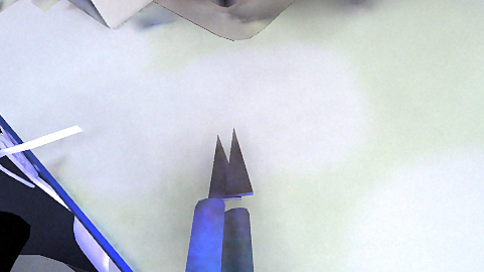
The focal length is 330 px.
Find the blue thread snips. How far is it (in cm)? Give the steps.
Location: (232, 268)
Endpoints: (188, 253), (252, 250)
Size in the image = √((252 − 188)² + (253 − 250)²) = 64 px
Physical size ≈ 2.3 cm
Distance = focal length × physical size ÷ size in the image = 330 × 2.3 ÷ 64 = 11.9 cm
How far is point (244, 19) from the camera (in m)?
0.249
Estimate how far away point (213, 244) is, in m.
0.118
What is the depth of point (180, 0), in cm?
27.1
